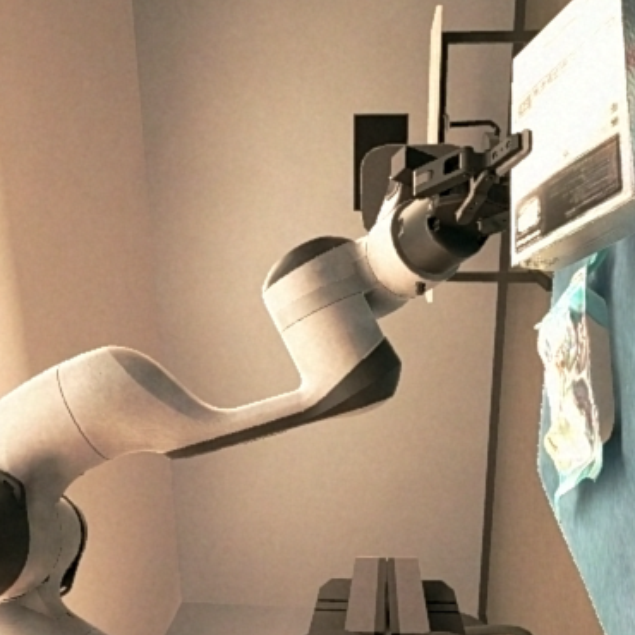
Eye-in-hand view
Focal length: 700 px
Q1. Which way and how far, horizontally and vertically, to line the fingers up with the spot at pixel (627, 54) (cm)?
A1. 15.6 centimeters right / 22.1 centimeters up

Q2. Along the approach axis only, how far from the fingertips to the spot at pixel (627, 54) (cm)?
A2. ~35.5 centimeters

